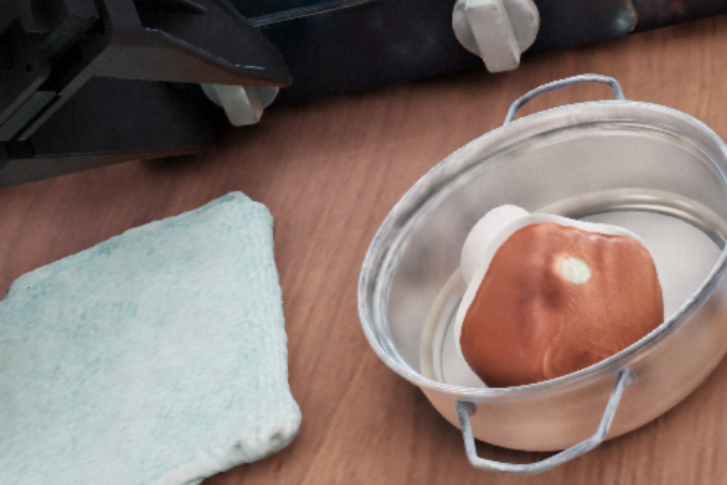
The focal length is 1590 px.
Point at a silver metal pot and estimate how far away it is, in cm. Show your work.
Pixel: (416, 284)
Edge pixels: (427, 396), (722, 141)
Apparent span = √((722 - 427)² + (396 - 141)²) = 390 px
Actual span ≈ 9.7 cm
Depth = focal length × actual span / apparent span = 1590 × 9.7 / 390 = 39.5 cm
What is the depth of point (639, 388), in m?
0.357
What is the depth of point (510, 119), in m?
0.435
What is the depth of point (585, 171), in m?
0.429
